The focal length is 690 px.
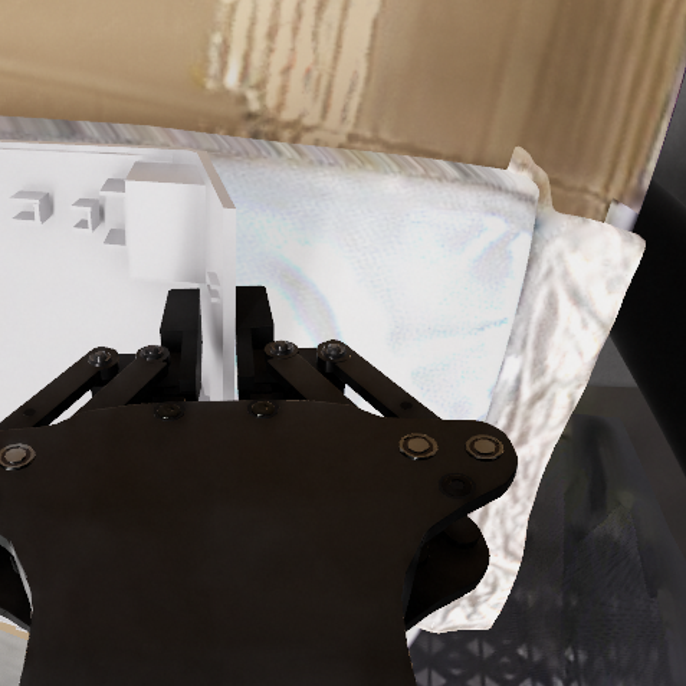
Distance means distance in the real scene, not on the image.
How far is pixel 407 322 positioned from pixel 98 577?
0.506 ft

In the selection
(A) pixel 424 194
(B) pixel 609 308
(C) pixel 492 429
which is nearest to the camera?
(C) pixel 492 429

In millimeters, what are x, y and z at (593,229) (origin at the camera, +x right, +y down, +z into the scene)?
(81, -33, 211)

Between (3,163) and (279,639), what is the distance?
14.6 cm

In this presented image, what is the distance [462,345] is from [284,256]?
65 millimetres

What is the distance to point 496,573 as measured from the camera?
286mm

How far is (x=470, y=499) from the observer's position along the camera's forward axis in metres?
0.10

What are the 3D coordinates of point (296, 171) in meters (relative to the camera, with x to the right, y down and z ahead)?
(-0.013, -0.049, 0.195)

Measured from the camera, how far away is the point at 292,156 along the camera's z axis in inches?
7.62

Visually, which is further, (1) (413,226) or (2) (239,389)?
(1) (413,226)

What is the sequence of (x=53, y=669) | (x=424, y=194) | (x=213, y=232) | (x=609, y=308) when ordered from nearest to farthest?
(x=53, y=669) < (x=213, y=232) < (x=424, y=194) < (x=609, y=308)

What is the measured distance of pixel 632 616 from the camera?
2.646 feet

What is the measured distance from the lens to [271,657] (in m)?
0.07

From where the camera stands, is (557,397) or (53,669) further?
(557,397)

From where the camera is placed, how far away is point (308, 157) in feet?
0.64

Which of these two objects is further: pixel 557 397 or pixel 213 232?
pixel 557 397

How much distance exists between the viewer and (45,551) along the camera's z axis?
3.15 inches

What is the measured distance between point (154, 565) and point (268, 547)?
14mm

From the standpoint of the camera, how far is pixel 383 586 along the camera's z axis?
0.266ft

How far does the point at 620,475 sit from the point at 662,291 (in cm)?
68.6

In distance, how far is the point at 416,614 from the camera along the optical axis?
0.10 m

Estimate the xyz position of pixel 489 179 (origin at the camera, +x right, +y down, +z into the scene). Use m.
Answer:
(0.044, -0.046, 0.196)

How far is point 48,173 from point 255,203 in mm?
63
